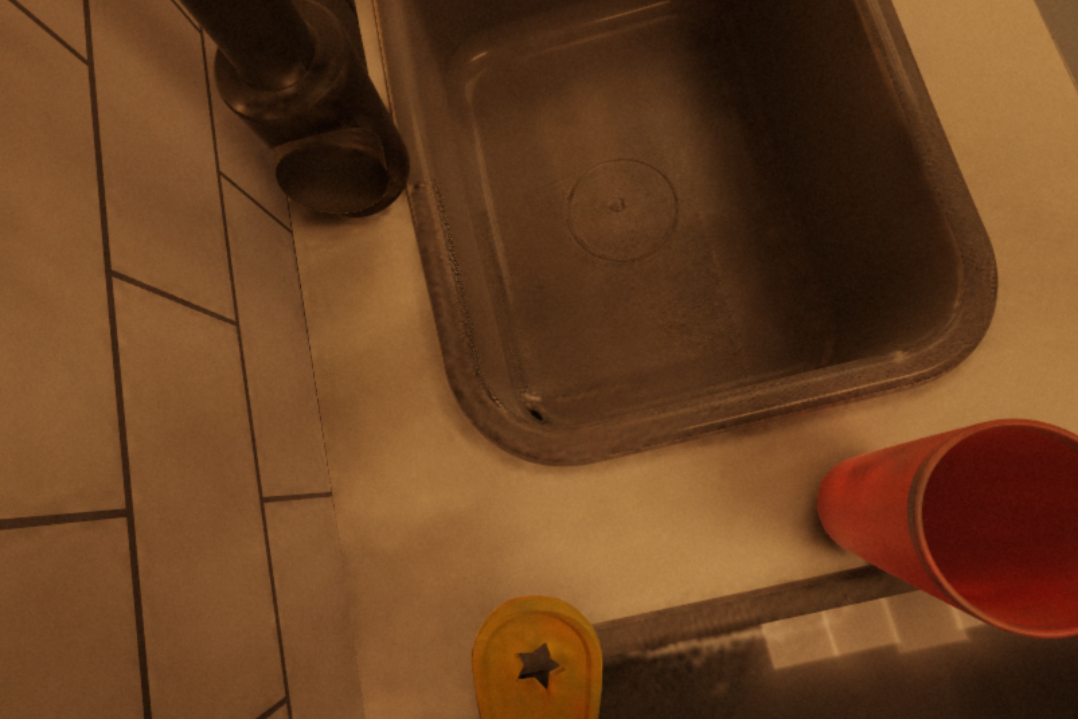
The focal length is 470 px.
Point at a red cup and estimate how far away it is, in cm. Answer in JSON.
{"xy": [971, 515], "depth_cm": 12.6}
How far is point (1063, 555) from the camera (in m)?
0.102
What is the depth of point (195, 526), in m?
0.102
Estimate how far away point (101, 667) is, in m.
0.077
